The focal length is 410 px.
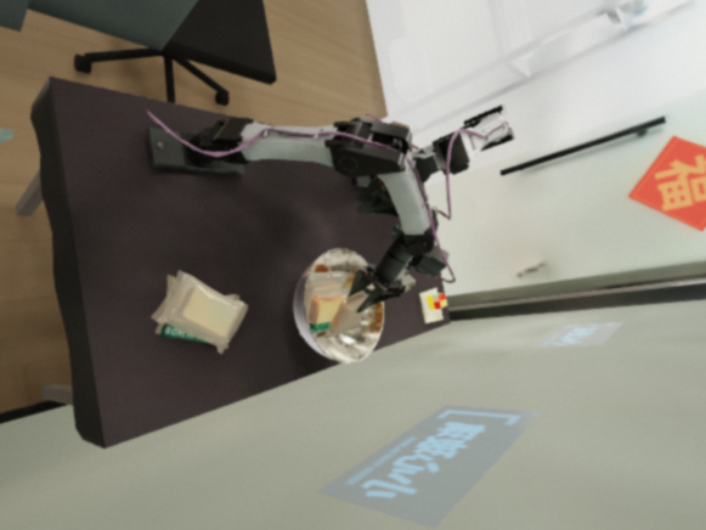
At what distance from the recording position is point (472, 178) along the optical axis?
2.650 m

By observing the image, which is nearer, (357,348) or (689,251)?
(357,348)

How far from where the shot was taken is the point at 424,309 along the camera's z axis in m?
1.458

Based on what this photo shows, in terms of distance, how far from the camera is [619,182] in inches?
83.72

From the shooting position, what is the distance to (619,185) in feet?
6.980

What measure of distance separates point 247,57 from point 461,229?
176.9 cm

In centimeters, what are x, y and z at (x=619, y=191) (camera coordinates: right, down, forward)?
(138.8, -38.3, 212.9)

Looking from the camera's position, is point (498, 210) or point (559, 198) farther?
point (498, 210)

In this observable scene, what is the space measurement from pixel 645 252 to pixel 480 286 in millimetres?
905

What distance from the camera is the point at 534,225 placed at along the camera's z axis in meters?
2.420

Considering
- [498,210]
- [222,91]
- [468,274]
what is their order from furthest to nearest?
1. [468,274]
2. [498,210]
3. [222,91]

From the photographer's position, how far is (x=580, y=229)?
226.2 cm

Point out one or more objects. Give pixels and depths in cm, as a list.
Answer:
- office chair (238,6): 143.9 cm
- wrapped bread pack (348,315): 95.4 cm

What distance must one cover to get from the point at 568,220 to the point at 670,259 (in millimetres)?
504

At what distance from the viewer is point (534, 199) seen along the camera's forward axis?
2.409 meters

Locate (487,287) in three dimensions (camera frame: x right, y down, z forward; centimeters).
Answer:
(87.5, 14.6, 263.8)

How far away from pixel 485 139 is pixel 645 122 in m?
1.641

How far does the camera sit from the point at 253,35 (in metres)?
1.466
